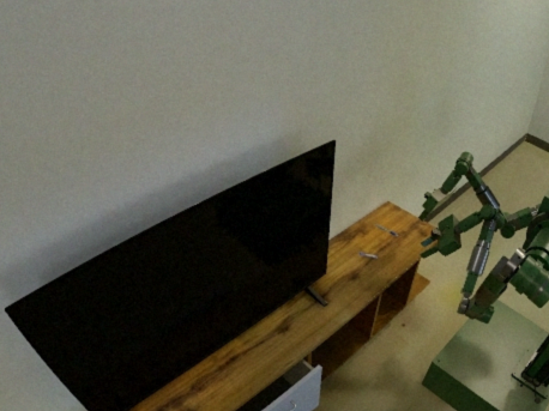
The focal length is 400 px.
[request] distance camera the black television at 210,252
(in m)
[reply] 1.01 meters.
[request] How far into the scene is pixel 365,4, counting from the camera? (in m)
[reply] 1.19 meters.
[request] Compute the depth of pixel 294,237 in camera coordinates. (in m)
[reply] 1.24 meters.
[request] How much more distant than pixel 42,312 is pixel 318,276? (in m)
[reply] 0.73 meters.
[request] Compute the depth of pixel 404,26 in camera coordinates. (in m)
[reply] 1.38 meters.
